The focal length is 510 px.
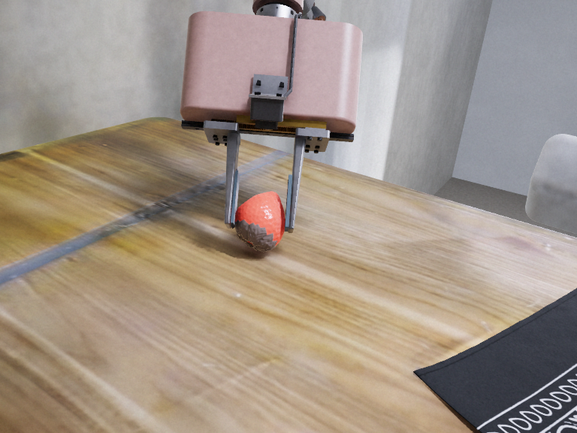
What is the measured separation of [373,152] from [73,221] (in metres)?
1.480

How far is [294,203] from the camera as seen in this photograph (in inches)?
15.62

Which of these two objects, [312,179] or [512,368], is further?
[312,179]

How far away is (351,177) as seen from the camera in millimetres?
581

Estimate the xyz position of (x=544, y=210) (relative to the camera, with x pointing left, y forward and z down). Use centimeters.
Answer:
(-39.9, 79.1, -1.0)

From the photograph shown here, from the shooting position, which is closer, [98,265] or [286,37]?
[98,265]

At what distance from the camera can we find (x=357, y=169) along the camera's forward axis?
1726 millimetres

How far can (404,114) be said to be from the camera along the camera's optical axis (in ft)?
6.512

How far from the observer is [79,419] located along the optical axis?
0.254m

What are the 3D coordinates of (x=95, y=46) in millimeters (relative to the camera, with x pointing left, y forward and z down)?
(275, 721, -241)

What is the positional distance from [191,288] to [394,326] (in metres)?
0.143

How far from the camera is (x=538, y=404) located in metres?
0.284

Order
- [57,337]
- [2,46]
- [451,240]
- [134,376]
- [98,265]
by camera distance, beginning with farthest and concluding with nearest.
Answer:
[2,46], [451,240], [98,265], [57,337], [134,376]

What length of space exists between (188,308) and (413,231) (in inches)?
8.96

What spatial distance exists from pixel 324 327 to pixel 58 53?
55.8 centimetres

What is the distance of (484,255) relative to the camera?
0.438m

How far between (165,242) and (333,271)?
0.140 m

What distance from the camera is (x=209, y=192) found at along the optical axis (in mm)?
514

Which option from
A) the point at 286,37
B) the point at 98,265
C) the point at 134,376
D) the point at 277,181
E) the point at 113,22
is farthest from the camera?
the point at 113,22

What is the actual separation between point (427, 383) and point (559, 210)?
590 mm

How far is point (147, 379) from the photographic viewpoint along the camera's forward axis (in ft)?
0.923

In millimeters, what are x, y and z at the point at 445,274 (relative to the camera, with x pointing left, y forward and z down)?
(-125, 405, 46)

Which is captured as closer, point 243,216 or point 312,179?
point 243,216
